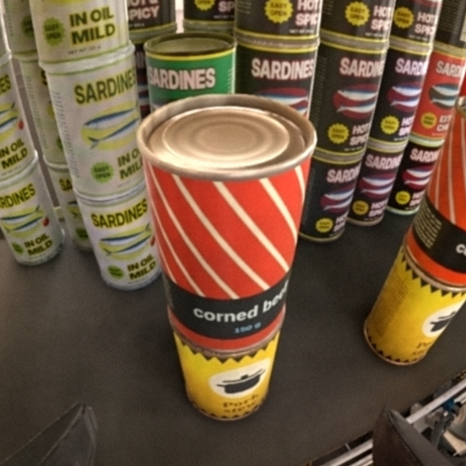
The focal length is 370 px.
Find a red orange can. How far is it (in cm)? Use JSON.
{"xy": [247, 197], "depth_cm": 9.4}
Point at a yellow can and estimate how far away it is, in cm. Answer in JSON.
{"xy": [224, 394], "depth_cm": 18.1}
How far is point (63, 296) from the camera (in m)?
0.27
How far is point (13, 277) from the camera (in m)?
0.28
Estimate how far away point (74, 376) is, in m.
0.23
